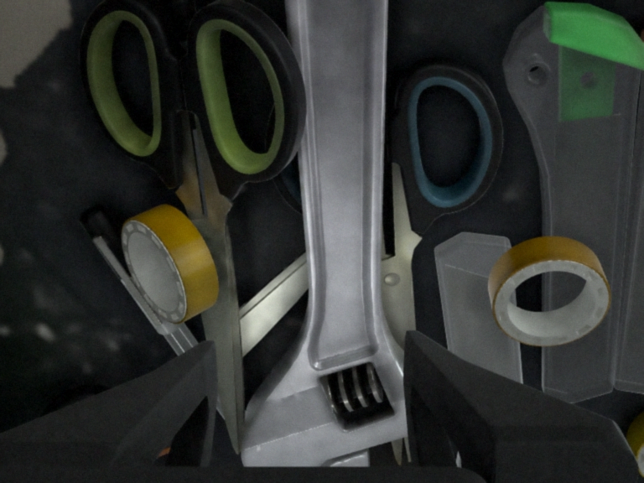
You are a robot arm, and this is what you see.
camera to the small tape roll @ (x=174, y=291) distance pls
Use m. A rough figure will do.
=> 0.24
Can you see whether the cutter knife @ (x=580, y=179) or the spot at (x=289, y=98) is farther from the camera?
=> cutter knife @ (x=580, y=179)
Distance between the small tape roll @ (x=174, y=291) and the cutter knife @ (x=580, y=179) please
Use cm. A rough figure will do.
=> 13
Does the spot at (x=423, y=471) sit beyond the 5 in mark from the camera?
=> no
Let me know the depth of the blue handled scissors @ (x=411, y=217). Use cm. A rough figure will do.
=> 23
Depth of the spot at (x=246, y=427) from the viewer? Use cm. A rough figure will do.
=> 26
